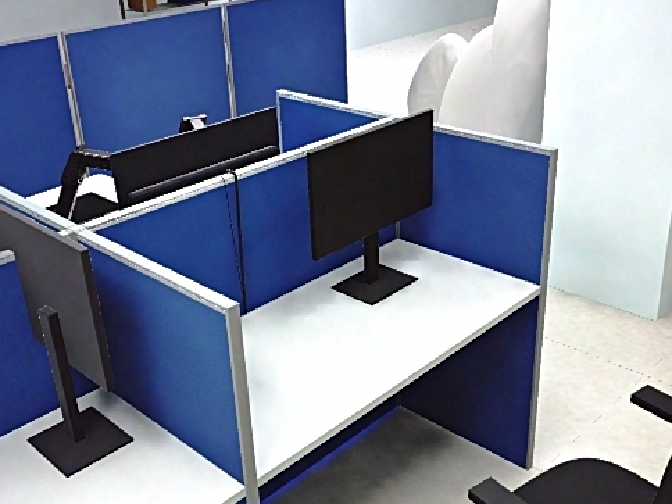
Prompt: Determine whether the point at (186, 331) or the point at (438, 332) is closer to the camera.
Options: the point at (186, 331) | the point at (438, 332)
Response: the point at (186, 331)

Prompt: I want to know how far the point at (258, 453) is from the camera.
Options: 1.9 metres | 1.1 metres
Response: 1.9 metres

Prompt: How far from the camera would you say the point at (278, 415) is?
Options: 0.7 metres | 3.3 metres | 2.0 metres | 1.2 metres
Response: 2.0 metres

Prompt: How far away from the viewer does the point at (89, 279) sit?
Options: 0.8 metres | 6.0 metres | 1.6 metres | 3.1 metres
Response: 1.6 metres

